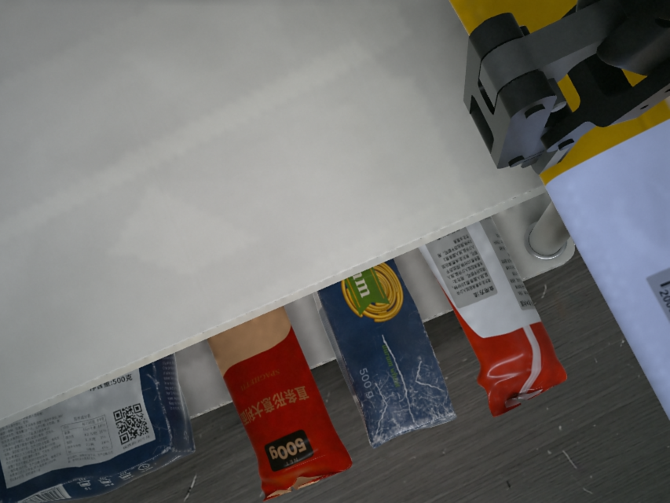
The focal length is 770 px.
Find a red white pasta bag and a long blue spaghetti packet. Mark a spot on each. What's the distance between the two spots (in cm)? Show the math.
Red white pasta bag: pixel (526, 361), depth ≈ 53.8 cm
Long blue spaghetti packet: pixel (399, 400), depth ≈ 54.4 cm
Offset across the image ≈ 9.2 cm
Depth offset = 54.4 - 53.8 = 0.6 cm
Distance = √(offset across the image² + depth offset²) = √(9.2² + 0.6²) = 9.2 cm
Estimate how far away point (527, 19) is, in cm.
28.2
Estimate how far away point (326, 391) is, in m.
0.65
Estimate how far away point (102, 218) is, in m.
0.34
